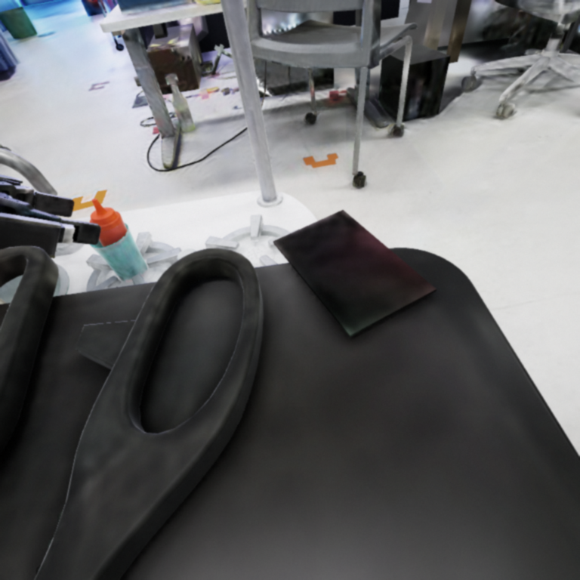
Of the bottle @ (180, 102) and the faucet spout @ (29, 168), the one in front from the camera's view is the faucet spout.
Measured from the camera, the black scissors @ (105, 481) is 2.2 inches away.
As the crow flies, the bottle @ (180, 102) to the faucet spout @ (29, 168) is 62.7 inches.
